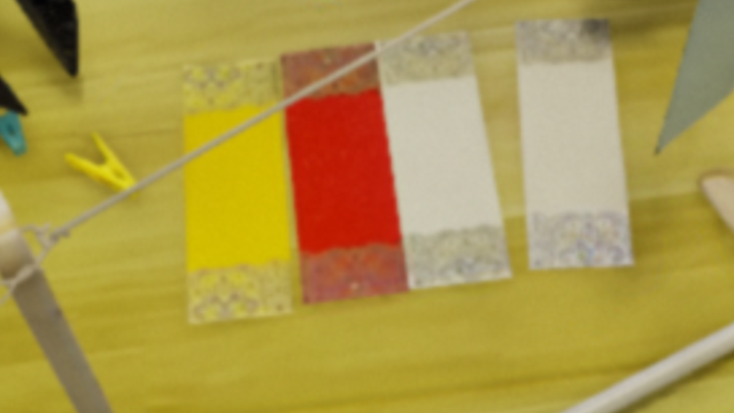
Quick one: depth of the surface at 503,238?
A. 403.9 cm
B. 92.3 cm
C. 844.8 cm
D. 193.1 cm
=> B. 92.3 cm
What's the distance to the red rectangular strip at 346,149 from the camera position?
A. 96.9 cm
B. 179.6 cm
=> A. 96.9 cm
What's the length of the vector from the surface at 192,219 to the red rectangular strip at 346,149?
A. 6.0 cm
B. 11.7 cm
=> B. 11.7 cm
Guess how far the surface at 192,219 is from the lens.
A. 54.0 cm
B. 94.9 cm
=> B. 94.9 cm
What's the range from the camera to the surface at 71,44?
A. 42.4 cm
B. 96.1 cm
C. 63.8 cm
=> B. 96.1 cm
